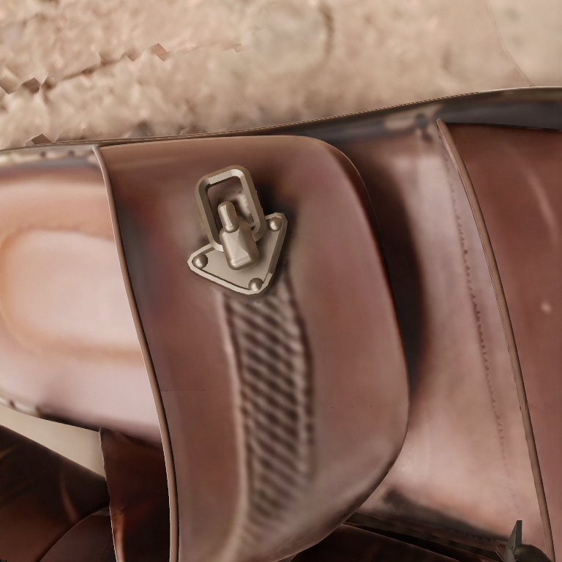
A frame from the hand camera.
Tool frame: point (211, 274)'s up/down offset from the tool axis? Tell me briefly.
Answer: That's 2.0 cm up, gripper frame.
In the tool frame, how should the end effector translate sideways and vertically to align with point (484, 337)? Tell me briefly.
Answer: Move 5.7 cm right and 1.1 cm down.
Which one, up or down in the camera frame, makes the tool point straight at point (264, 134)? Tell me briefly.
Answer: Needs to go up.
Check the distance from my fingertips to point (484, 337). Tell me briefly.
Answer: 9.8 cm, roughly.
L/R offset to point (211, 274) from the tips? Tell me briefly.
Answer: It's 1.2 cm left.
